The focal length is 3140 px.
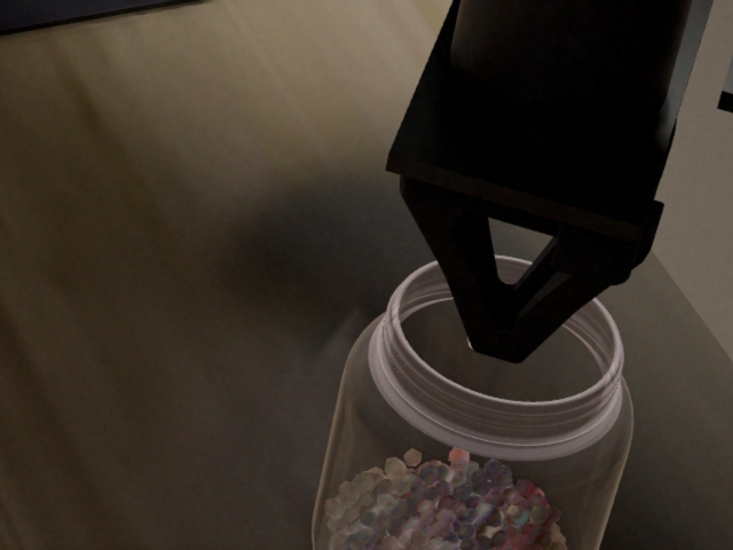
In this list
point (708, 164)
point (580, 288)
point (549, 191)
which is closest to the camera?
point (549, 191)

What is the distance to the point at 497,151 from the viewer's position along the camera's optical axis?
2.566 ft

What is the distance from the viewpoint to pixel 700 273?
2176 millimetres

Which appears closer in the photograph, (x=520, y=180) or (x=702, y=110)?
(x=520, y=180)

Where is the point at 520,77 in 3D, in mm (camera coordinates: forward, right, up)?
(779, 38, 49)

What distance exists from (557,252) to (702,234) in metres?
1.427

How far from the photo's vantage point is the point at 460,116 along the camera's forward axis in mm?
790

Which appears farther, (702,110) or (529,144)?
(702,110)

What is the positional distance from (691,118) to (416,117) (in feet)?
5.010

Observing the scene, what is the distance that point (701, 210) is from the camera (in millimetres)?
2224

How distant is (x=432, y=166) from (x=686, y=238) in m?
1.440

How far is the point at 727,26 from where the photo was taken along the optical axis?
238.0cm

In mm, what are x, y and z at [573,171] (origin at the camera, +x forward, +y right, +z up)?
(781, 51, 26)

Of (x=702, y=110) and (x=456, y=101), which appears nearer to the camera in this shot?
(x=456, y=101)

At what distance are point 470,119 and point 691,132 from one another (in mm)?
1511

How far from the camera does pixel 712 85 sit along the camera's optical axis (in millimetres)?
2327

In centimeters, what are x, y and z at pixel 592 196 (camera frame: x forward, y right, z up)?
(77.5, 5.6, 1.9)

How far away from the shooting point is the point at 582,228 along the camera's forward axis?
30.95 inches

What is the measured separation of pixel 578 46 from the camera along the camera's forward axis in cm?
76.8

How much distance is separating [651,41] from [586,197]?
1.63 inches

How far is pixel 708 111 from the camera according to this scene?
2.304m

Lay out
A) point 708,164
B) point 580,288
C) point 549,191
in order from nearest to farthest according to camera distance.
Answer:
1. point 549,191
2. point 580,288
3. point 708,164

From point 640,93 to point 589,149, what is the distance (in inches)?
0.75
